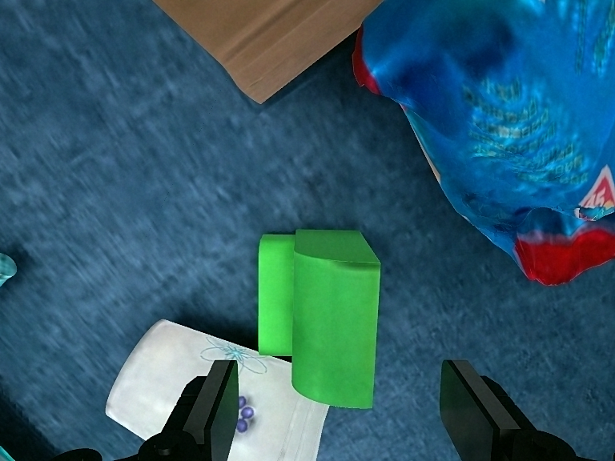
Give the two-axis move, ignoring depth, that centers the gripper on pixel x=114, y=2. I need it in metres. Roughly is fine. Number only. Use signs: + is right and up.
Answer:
-0.10, +0.15
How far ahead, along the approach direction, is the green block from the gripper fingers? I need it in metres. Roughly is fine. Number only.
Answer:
0.04
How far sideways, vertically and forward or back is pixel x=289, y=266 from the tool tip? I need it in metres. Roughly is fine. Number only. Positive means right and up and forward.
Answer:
-0.02, +0.02, +0.07
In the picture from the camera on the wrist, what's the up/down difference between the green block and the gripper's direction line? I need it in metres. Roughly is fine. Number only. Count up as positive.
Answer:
+0.01
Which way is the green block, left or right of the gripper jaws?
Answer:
left
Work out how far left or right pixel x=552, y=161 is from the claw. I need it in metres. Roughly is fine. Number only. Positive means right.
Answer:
+0.08
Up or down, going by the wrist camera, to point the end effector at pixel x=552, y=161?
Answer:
up
